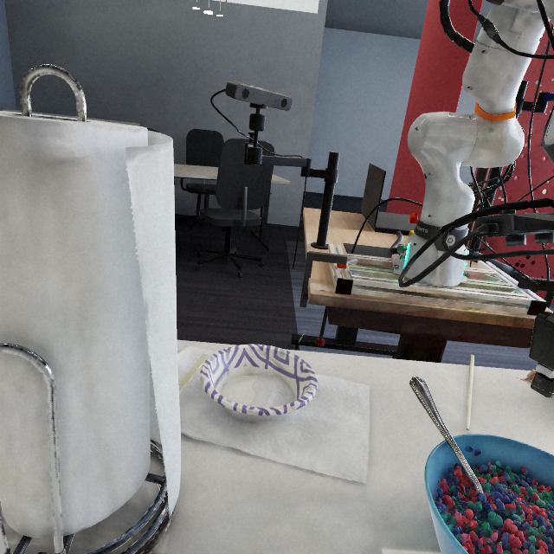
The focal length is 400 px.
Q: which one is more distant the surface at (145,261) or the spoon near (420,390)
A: spoon near (420,390)
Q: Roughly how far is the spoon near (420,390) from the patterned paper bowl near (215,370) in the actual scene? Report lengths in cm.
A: 25.6
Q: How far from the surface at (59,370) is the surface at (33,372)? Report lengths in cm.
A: 1.4
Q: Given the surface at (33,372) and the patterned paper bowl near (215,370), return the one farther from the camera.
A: patterned paper bowl near (215,370)
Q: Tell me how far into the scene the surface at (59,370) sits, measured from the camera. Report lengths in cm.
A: 24.4
